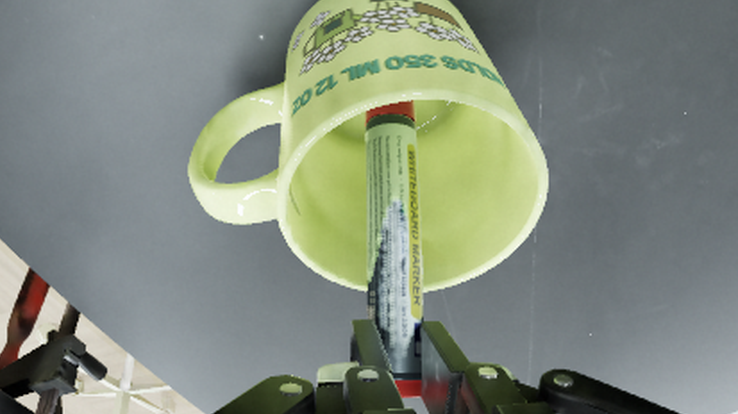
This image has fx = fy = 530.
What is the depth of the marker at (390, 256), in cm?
16.4
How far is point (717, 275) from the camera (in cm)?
35.1
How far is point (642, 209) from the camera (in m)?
0.29
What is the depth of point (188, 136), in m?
0.25
